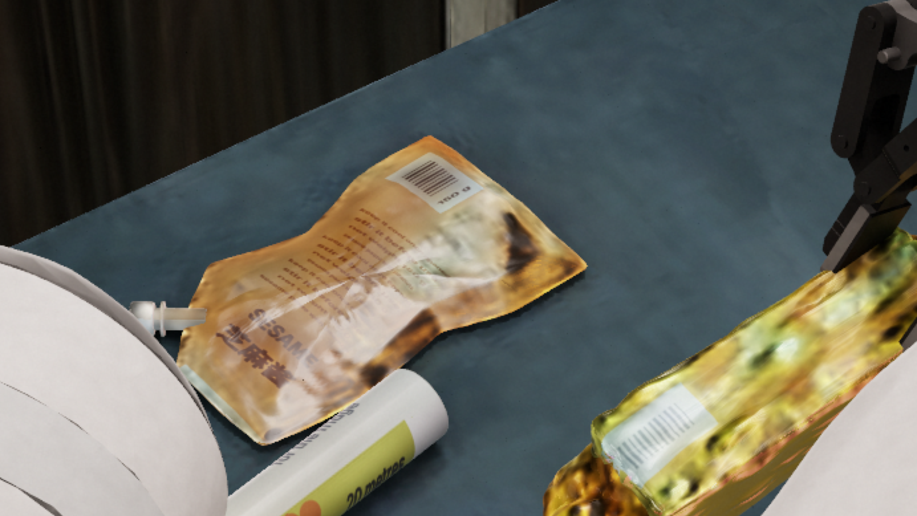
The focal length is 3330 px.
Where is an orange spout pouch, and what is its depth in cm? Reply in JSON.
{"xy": [275, 374], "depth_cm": 148.5}
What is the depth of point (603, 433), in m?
1.197
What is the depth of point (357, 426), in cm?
142.9
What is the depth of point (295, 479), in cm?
140.8
